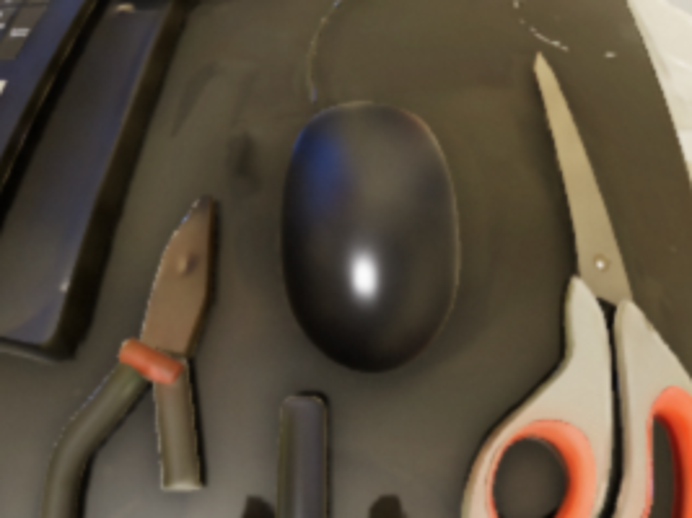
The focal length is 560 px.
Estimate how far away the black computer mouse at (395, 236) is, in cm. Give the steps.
Actual size ≈ 5.5 cm
Endpoints: (279, 236), (458, 236)
Size in the image = 458 − 279 = 179 px
Distance from the camera = focal length × actual size / size in the image = 560 × 5.5 / 179 = 17.2 cm
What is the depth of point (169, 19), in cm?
23.6
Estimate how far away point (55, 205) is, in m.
0.180
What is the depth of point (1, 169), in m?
0.173
